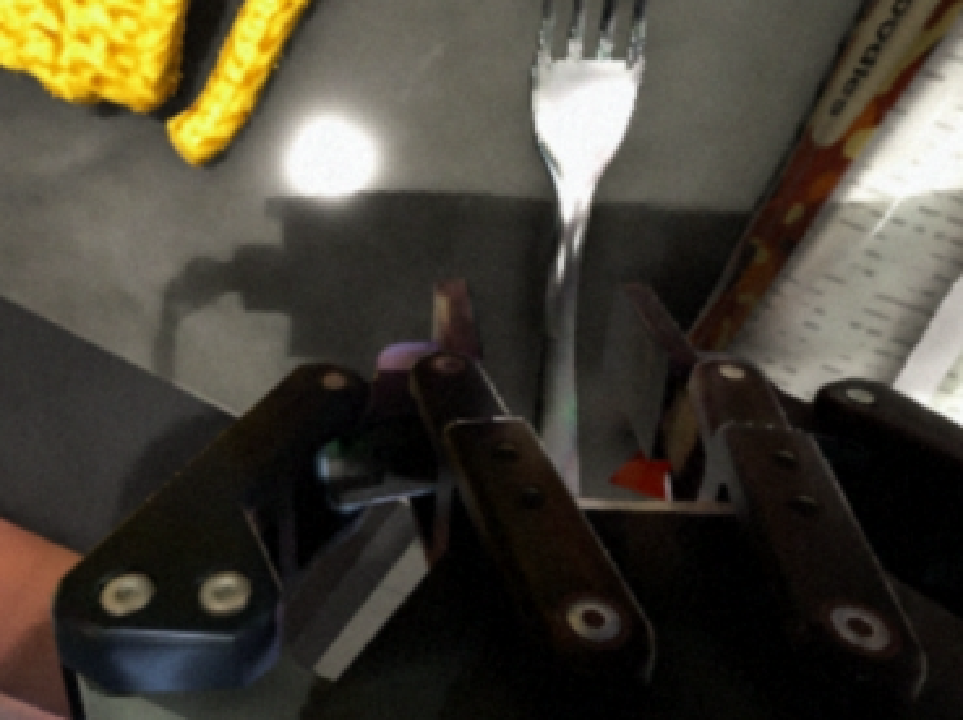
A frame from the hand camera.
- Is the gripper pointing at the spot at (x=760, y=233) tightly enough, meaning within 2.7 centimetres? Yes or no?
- no
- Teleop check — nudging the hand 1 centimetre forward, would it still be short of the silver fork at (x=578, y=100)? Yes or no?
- yes
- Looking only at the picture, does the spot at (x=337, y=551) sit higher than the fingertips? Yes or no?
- No.
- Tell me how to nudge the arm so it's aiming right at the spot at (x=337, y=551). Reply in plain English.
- About 5.8 centimetres to the left and 17.0 centimetres down.
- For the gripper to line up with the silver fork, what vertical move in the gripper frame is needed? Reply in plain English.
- Go 4.3 centimetres up.
